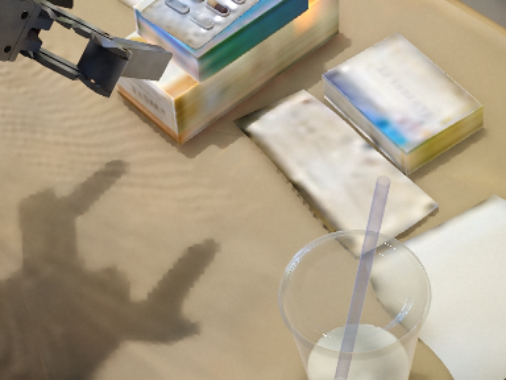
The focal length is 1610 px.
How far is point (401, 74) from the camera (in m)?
1.194
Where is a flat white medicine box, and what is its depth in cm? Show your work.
Location: (392, 110)
Edge pixels: (354, 55), (451, 146)
Span in the image = sqrt((451 - 354)^2 + (146 - 55)^2) = 133 px
Real span ≈ 10.4 cm
Distance = focal length * real span / span in the image = 1610 * 10.4 / 133 = 125.9 cm
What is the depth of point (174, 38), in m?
1.147
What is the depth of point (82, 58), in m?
0.979
